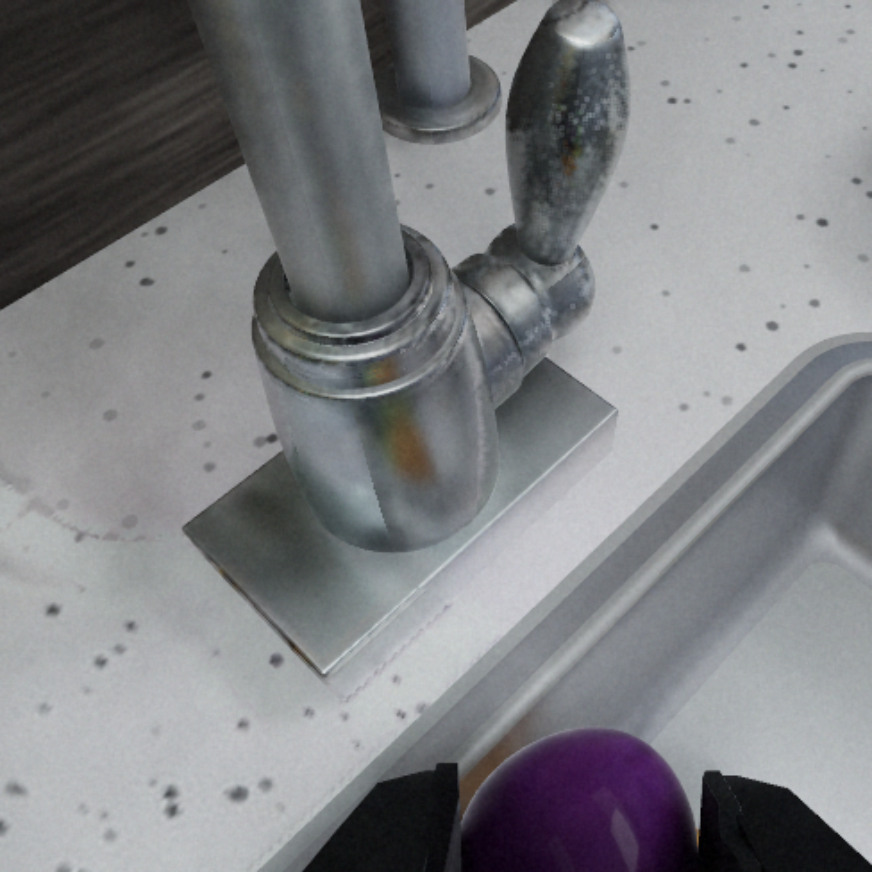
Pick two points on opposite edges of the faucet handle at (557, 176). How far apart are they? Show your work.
Physical span ≈ 5.9 cm
Edges: (508, 328), (612, 9)
Span in the image = √((612 − 508)² + (328 − 9)²) = 336 px
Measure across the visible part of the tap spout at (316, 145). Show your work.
Physical span ≈ 1.9 cm
Edges: (248, 170), (382, 122)
Span in the image = √((382 − 248)² + (170 − 122)²) = 142 px
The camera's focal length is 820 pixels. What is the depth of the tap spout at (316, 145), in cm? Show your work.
Distance = focal length × physical span ÷ span in the image = 820 × 1.9 ÷ 142 = 11.0 cm
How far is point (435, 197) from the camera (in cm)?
25.7
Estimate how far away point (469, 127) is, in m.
0.27
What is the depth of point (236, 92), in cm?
9.8
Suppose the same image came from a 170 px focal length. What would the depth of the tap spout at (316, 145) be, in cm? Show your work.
Distance = focal length × physical span ÷ span in the image = 170 × 1.9 ÷ 142 = 2.3 cm
